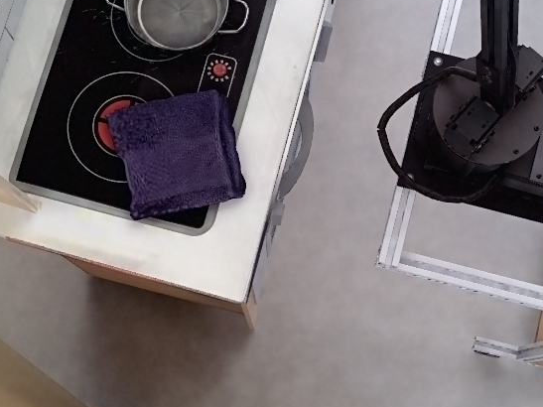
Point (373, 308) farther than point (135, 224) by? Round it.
0.66 m
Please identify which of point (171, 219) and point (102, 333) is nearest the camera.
point (171, 219)
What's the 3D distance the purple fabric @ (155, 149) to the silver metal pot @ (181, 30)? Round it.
0.12 m
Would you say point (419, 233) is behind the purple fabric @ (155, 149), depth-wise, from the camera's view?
yep
